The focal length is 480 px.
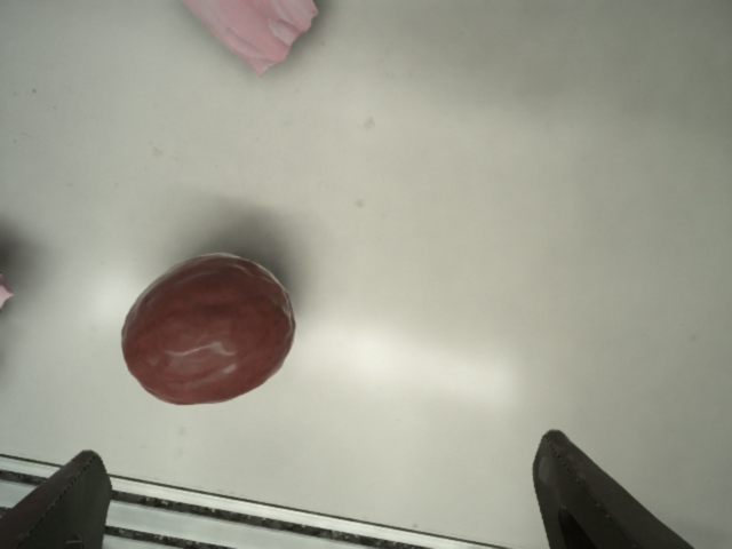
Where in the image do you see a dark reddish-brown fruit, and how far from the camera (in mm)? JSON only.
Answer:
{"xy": [187, 317], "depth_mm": 206}

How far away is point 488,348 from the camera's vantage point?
284 mm

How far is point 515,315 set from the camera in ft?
0.91

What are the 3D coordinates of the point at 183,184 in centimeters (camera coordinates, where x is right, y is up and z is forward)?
(-9.9, 4.9, 25.8)

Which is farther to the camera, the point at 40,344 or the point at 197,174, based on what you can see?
the point at 40,344

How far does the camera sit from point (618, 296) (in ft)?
0.90

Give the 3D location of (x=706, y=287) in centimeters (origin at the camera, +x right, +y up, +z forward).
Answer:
(19.5, -0.8, 27.3)

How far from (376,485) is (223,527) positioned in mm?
109

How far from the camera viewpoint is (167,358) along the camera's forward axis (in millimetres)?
207

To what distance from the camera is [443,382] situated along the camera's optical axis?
0.29 metres

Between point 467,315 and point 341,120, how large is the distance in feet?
0.43

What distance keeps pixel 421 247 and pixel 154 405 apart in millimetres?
191

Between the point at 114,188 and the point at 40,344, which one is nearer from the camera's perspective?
the point at 114,188

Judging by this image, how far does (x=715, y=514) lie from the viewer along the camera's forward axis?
316 millimetres

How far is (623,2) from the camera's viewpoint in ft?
0.77

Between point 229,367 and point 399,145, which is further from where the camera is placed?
point 399,145

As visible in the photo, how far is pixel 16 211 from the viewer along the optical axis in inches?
10.35

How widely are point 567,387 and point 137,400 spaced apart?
26.5 cm
